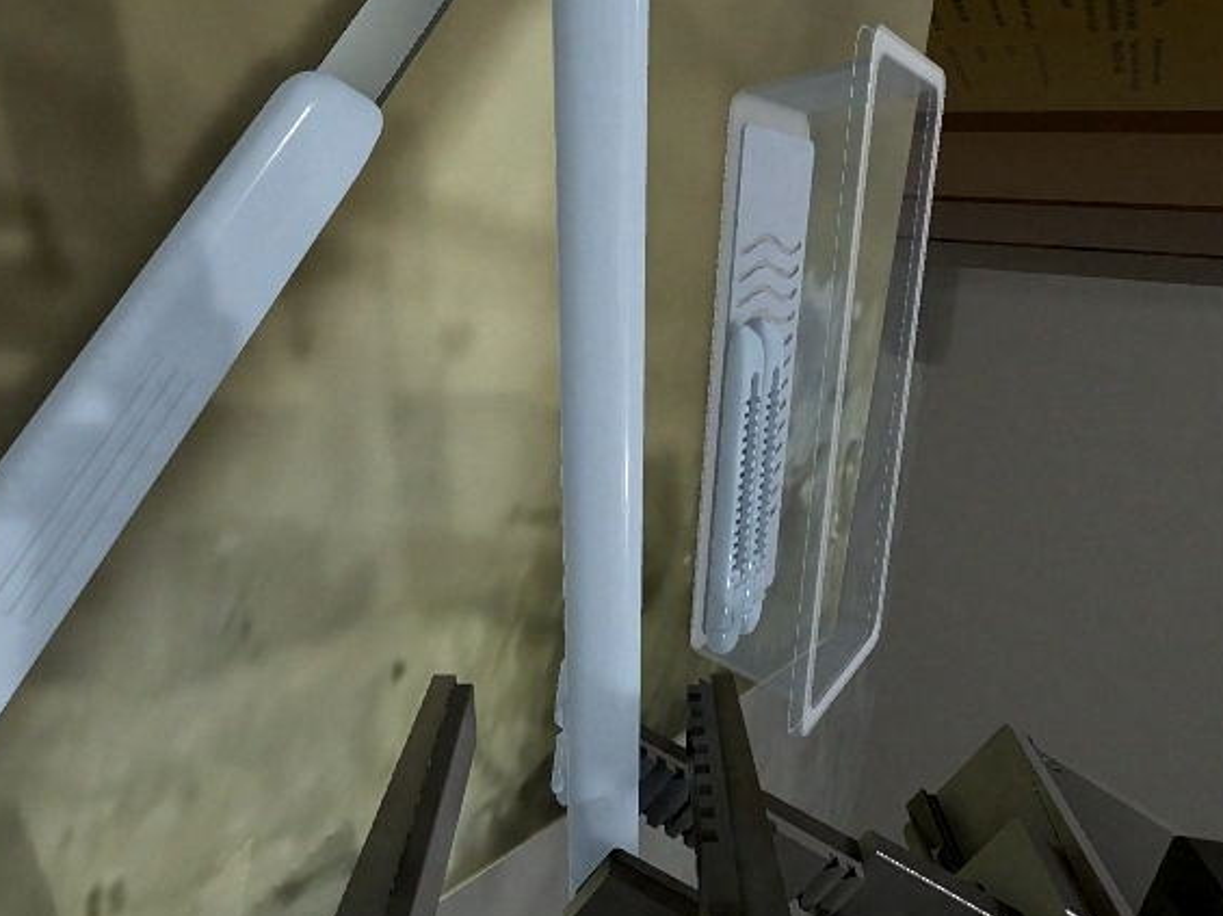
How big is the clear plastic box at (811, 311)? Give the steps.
Physical size ≈ 26.2 cm
Opposite edges: (768, 688), (841, 63)
Size in pixels = √((841 - 768)² + (688 - 63)²) = 629 px
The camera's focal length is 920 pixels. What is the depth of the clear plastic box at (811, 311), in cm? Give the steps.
Distance from the camera = focal length × physical size / size in pixels = 920 × 26.2 / 629 = 38.3 cm
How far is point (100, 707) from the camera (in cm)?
18.4
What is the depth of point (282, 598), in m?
0.219
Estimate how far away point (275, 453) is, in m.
0.211
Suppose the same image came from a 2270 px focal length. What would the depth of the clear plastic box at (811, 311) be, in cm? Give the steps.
Distance from the camera = focal length × physical size / size in pixels = 2270 × 26.2 / 629 = 94.6 cm
